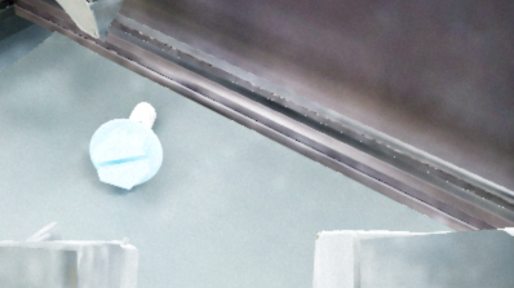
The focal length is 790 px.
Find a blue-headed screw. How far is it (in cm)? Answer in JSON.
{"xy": [116, 158], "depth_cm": 35.9}
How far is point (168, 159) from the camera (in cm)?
39.4
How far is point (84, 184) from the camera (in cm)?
37.7
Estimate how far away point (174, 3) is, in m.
0.445
